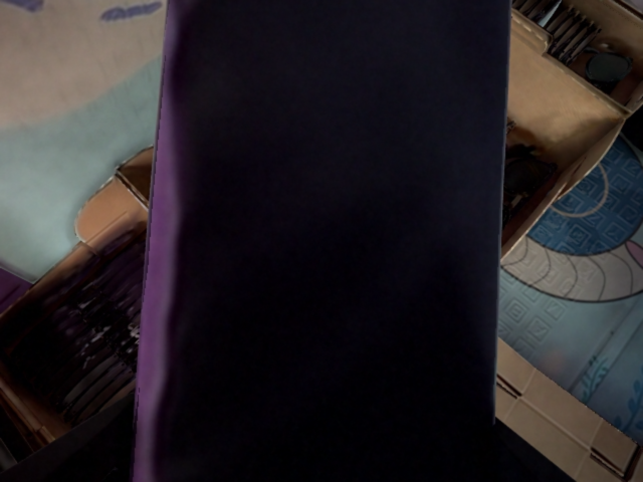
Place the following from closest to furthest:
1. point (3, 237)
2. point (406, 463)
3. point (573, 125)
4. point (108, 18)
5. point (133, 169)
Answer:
1. point (406, 463)
2. point (108, 18)
3. point (3, 237)
4. point (133, 169)
5. point (573, 125)

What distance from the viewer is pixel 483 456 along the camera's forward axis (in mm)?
93

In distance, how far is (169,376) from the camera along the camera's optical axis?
9.1cm

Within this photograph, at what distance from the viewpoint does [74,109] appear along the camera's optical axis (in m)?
0.292

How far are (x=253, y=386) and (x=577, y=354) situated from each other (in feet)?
1.424

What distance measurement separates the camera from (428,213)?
95 mm

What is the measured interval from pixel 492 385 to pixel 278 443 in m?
0.043

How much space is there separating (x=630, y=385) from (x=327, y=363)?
454mm

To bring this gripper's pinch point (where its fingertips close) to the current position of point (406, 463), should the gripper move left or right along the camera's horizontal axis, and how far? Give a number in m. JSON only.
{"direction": "right", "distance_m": 0.019}

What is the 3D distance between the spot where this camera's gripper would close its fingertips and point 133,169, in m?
0.320

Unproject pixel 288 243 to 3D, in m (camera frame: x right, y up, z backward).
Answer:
(-0.006, 0.000, -0.093)

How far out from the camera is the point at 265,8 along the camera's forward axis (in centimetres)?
9.7

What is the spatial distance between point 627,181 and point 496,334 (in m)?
0.497

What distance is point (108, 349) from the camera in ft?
1.307

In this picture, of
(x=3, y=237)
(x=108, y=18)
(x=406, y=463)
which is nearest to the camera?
(x=406, y=463)

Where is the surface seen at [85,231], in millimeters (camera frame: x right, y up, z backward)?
(-184, 7, -380)

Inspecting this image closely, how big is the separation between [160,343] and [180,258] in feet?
0.054

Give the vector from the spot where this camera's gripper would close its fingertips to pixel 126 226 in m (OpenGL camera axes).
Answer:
(-0.168, 0.053, -0.320)

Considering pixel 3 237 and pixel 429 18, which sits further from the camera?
pixel 3 237

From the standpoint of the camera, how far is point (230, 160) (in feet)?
0.307

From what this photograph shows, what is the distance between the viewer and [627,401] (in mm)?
432

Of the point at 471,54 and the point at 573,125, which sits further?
the point at 573,125

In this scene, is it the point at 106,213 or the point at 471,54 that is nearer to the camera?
the point at 471,54

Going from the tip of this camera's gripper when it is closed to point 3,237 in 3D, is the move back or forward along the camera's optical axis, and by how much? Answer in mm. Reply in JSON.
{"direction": "forward", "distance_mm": 215}

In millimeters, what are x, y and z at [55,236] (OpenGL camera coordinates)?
(-200, 3, -367)

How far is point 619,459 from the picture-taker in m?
0.381

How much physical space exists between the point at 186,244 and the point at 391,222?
0.130ft
